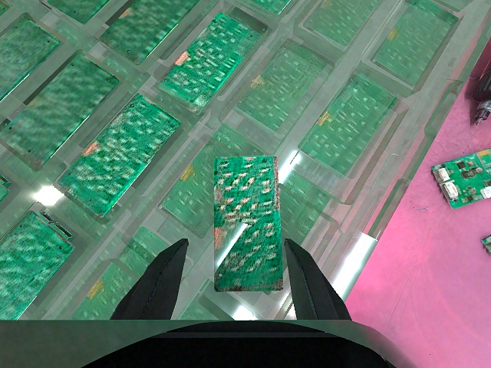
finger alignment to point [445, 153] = right by 22.5 cm / up by 1.6 cm
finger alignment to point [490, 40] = right by 30.9 cm / up by 12.8 cm
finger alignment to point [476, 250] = right by 23.7 cm / down by 6.1 cm
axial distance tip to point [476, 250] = 4.3 cm
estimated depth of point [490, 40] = 22.5 cm
